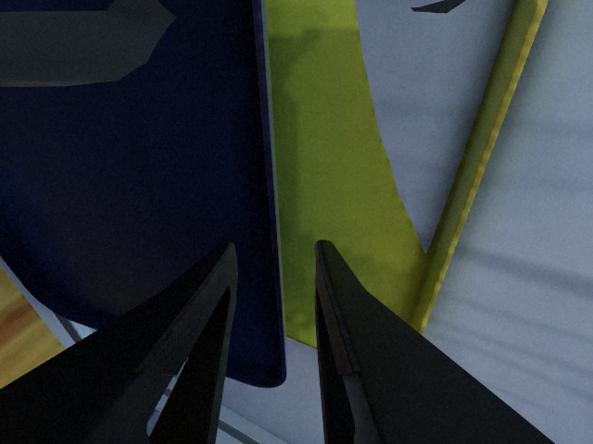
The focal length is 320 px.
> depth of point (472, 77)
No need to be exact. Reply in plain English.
In camera coordinates, point (472, 77) has a depth of 10 centimetres.
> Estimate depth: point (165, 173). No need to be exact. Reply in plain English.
In this image, the depth of point (165, 173) is roughly 14 centimetres.
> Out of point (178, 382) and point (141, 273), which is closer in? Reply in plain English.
Of point (141, 273) and point (178, 382), the one nearer the lens is point (178, 382).
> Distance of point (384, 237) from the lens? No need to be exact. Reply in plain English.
The camera depth at point (384, 237) is 15 centimetres.
